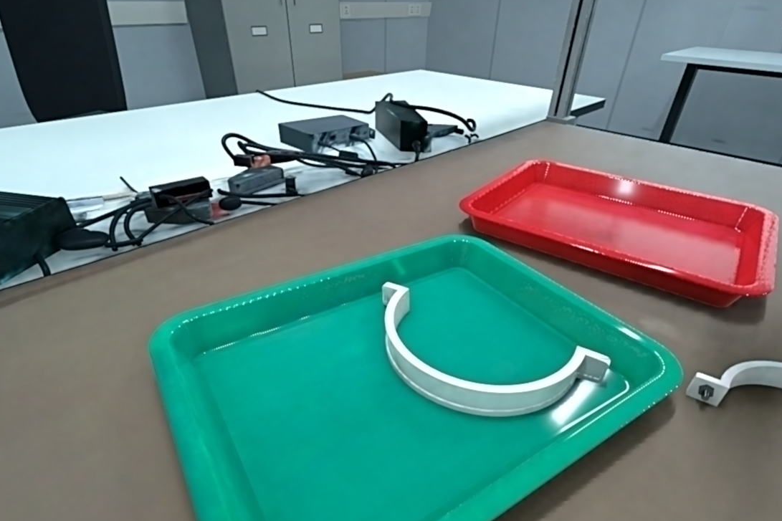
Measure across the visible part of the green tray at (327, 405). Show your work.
Actual size: about 33.5 cm
Opposite edges: (190, 495), (672, 354)
Apparent size = sqrt((672 - 190)^2 + (495 - 354)^2) = 502 px
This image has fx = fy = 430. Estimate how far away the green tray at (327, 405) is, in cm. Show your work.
Distance = focal length * actual size / apparent size = 430 * 33.5 / 502 = 28.7 cm
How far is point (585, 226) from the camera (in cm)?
56.7
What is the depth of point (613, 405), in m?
0.281
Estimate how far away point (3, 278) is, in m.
0.440
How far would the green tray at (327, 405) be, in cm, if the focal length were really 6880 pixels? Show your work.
Distance = focal length * actual size / apparent size = 6880 * 33.5 / 502 = 459.1 cm
